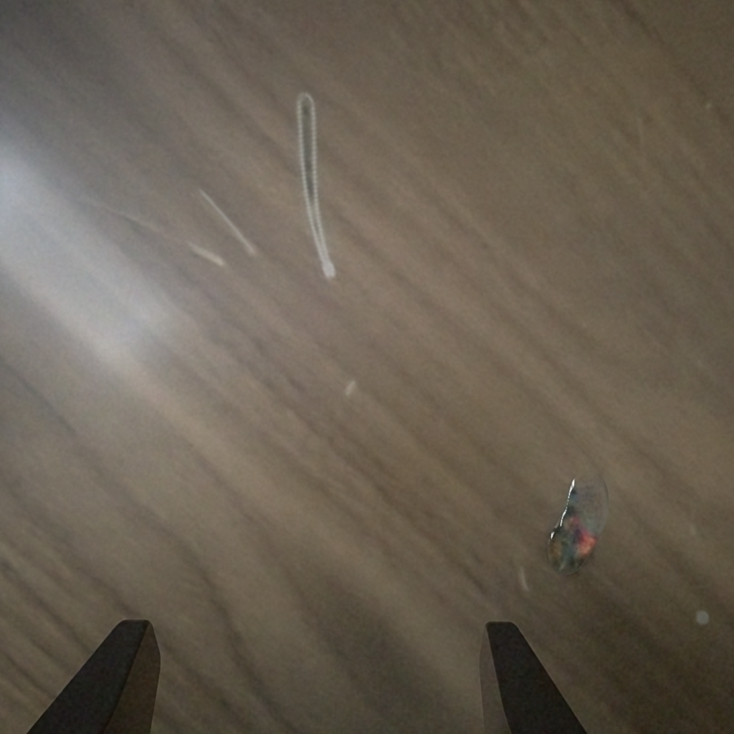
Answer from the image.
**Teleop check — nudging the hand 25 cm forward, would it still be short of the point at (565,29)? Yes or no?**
No

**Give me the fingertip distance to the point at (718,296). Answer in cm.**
13.1 cm

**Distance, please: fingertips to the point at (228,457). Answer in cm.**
6.8 cm

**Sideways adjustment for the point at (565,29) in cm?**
Right: 5.2 cm

